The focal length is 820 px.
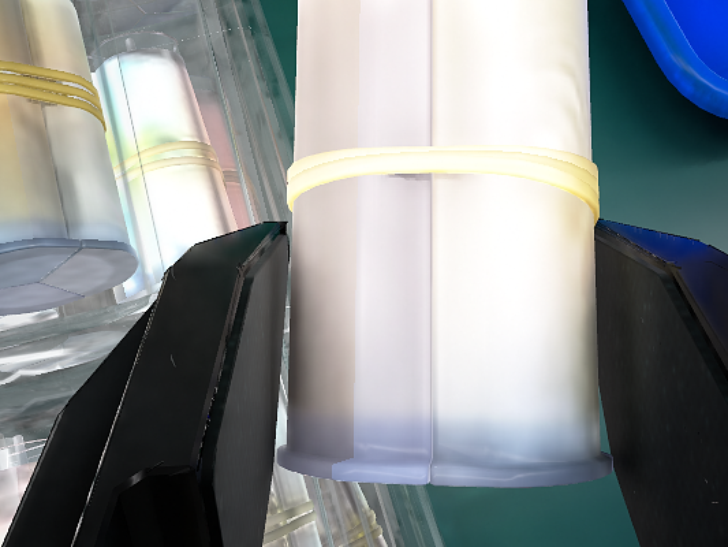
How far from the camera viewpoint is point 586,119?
3.59 inches

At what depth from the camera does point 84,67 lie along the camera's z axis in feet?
0.553

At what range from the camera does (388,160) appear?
0.085 meters

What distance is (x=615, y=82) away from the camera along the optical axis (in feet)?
0.956

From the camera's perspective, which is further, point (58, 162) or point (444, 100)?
point (58, 162)

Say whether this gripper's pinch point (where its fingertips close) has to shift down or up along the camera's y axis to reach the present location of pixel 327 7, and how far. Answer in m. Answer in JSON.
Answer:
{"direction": "up", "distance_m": 0.024}

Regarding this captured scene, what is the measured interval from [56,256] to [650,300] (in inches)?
4.22

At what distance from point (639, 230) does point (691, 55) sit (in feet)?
0.615

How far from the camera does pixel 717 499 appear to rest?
2.61 inches

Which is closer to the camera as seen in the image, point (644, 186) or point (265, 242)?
point (265, 242)

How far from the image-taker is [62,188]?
0.502ft

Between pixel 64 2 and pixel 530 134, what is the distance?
0.406 feet

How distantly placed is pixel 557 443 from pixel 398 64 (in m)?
0.042

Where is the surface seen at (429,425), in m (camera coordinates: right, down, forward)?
(0.007, 0.016, 0.084)

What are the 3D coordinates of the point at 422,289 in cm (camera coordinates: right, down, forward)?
(0.6, 0.2, 8.5)

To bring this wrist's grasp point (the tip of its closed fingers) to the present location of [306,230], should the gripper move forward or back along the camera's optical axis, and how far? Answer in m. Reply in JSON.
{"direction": "back", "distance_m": 0.018}

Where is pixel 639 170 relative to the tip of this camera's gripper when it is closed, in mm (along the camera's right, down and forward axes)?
(85, -30, 174)

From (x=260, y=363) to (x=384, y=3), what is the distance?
0.040 meters

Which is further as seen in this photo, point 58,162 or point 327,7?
point 58,162

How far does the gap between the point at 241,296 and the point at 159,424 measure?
0.059ft

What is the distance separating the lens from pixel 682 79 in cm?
26.0

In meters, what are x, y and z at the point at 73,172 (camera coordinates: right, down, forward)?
(-0.055, -0.019, 0.155)

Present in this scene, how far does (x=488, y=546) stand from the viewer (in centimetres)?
24.6

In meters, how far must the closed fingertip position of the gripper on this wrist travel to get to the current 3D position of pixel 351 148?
0.026

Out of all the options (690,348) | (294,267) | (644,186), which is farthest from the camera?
(644,186)

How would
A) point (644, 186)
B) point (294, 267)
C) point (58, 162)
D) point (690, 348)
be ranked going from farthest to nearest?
point (644, 186), point (58, 162), point (294, 267), point (690, 348)

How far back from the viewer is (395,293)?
3.35 inches
